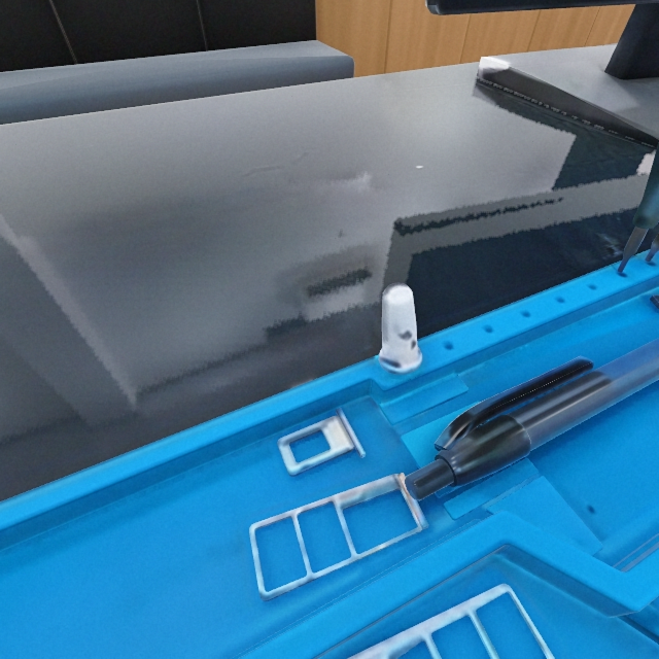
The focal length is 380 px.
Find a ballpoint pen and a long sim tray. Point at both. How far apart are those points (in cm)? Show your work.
Ballpoint pen: at (571, 403), depth: about 9.3 cm
Long sim tray: at (380, 490), depth: about 8.8 cm
Difference across the image: about 5.2 cm
Depth difference = 9.3 - 8.8 = 0.5 cm
Distance = sqrt(difference across the image^2 + depth difference^2) = sqrt(5.2^2 + 0.5^2) = 5.2 cm
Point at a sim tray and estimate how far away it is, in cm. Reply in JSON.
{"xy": [427, 626], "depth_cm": 7.1}
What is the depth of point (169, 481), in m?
0.09
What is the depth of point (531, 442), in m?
0.09
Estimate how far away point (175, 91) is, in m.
1.49
